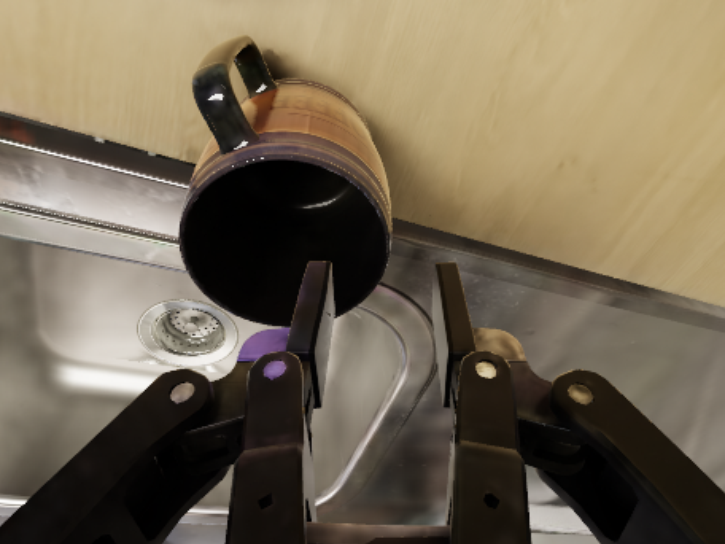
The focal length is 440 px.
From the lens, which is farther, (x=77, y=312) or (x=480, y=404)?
(x=77, y=312)

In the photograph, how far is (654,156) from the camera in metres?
0.283

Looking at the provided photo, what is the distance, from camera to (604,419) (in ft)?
0.286

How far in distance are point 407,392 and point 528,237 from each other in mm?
194

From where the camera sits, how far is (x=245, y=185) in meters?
0.268

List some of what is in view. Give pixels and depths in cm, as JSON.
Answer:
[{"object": "sink strainer", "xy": [201, 331], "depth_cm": 61.2}]

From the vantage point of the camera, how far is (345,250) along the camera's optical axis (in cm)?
24.7

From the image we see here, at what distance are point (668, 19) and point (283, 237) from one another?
25.6 centimetres

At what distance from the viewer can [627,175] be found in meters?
0.291

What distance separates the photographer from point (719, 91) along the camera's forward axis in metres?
0.256

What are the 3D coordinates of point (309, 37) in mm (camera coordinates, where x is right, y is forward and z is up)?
(-28, 224, 127)

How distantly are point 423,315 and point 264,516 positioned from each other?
0.305 meters

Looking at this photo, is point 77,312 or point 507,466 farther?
point 77,312

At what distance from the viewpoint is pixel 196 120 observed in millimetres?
250

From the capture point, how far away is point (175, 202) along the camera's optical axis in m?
0.289

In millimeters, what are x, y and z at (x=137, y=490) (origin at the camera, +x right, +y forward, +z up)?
(-45, 97, -43)

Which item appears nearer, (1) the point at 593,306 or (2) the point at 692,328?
(1) the point at 593,306

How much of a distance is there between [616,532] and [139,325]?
1.853 ft
